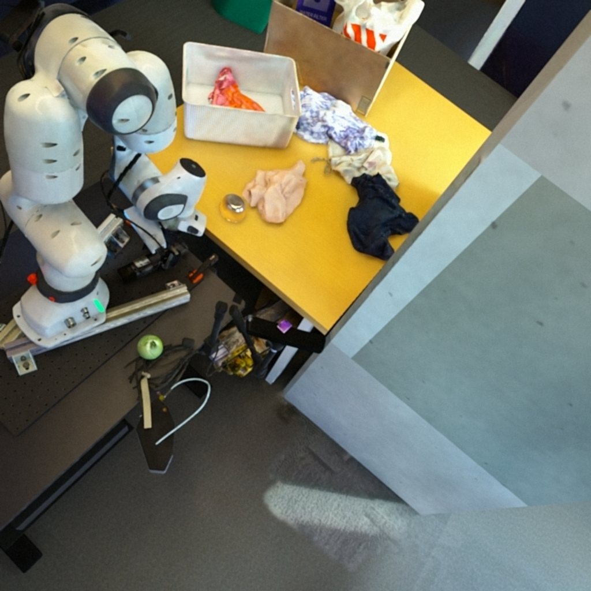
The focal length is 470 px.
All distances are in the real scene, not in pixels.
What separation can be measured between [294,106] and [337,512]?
1.583 m

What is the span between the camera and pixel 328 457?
78.36 inches

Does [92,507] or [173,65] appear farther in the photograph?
[173,65]

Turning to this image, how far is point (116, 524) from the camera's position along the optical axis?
170.3cm

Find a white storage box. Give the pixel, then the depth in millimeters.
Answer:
(254, 78), 1743 millimeters

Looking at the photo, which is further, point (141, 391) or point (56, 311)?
point (141, 391)

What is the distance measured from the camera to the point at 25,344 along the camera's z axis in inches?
45.64

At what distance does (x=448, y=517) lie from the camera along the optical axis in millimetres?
2001

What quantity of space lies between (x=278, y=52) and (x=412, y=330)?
123.4 cm

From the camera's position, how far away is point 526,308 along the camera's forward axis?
2.985 feet

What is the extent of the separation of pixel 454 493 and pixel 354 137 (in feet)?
4.348

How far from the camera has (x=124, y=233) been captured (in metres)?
1.366

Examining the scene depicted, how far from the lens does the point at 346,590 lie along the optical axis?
5.859ft

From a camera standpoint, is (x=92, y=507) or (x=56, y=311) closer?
(x=56, y=311)

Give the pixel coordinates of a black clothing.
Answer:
(374, 202)

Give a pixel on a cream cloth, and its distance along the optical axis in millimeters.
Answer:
(361, 164), 1726 millimeters

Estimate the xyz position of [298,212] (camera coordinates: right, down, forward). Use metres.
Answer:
(0.009, -0.278, 1.593)

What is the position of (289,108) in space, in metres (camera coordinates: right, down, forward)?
(-0.022, -0.673, 1.709)

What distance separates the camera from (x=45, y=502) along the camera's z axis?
5.207 feet

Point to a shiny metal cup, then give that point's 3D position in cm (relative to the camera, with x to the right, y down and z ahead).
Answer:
(231, 206), at (-19.7, -27.6, 146.7)

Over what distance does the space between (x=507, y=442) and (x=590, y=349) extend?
1.514ft
